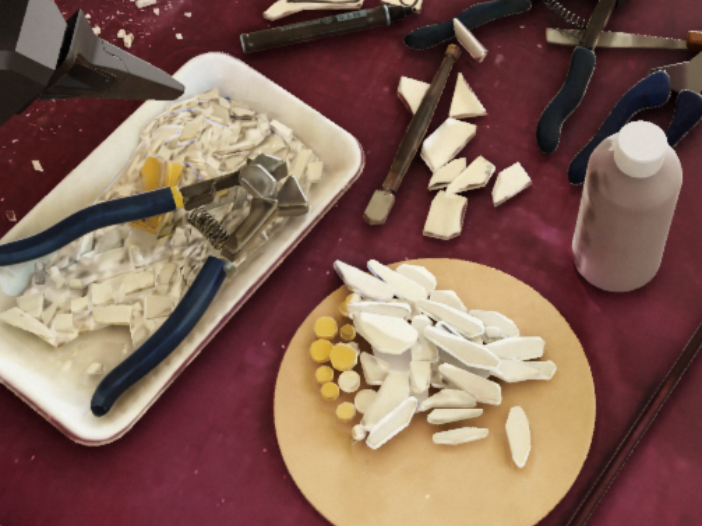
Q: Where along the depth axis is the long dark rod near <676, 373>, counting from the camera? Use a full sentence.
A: Seen from the camera, the long dark rod near <676, 373> lies at a depth of 872 mm.
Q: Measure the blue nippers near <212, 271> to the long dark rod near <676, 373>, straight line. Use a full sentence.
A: The straight-line distance between the blue nippers near <212, 271> and the long dark rod near <676, 373> is 310 mm.
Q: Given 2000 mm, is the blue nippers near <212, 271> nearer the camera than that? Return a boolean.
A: true
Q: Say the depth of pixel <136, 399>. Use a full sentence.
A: From where the picture was taken, pixel <136, 399> is about 880 mm away.
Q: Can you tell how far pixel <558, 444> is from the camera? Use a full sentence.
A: Pixel <558, 444> is at a depth of 859 mm.
